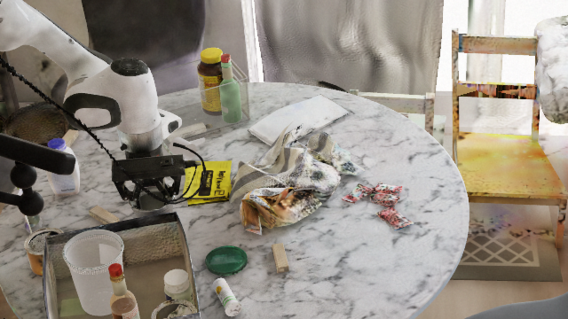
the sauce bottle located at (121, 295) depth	1.81 metres
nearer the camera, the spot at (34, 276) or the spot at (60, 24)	the spot at (34, 276)
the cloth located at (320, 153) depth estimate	2.28 metres
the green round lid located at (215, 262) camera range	2.04 metres
